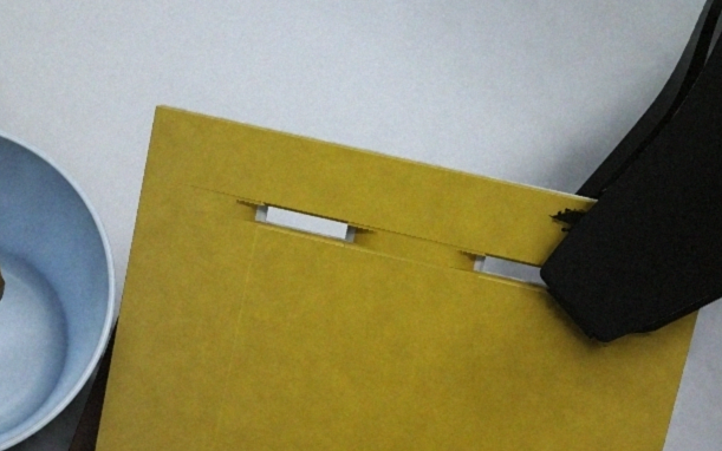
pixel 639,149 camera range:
25.6 cm
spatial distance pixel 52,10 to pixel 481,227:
17.5 cm
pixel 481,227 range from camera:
25.4 cm
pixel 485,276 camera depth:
25.6 cm
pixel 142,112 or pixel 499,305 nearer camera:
pixel 499,305
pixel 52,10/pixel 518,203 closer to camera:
pixel 518,203
